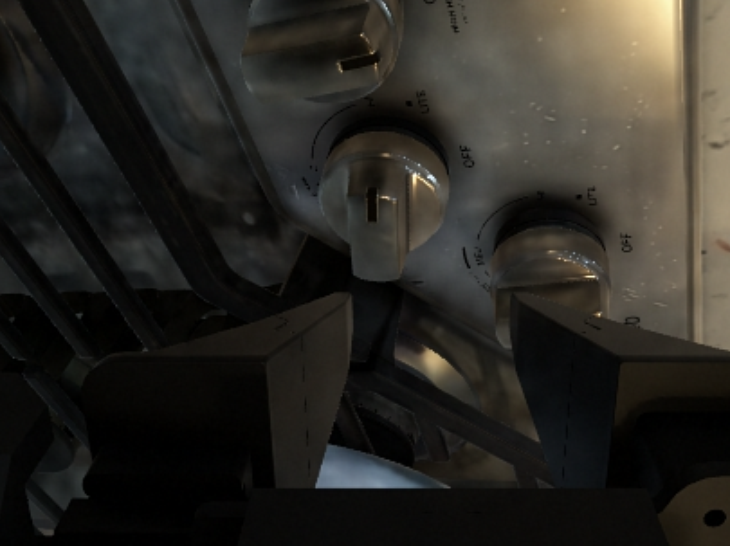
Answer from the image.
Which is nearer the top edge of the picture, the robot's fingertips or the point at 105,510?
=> The robot's fingertips are nearer the top of the picture than the point at 105,510.
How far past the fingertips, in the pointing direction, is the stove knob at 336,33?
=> Roughly 0.030 m ahead of the tips.
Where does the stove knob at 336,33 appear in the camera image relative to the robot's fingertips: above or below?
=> In the camera image, the stove knob at 336,33 is above the robot's fingertips.
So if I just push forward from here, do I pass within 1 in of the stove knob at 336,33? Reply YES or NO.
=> NO.
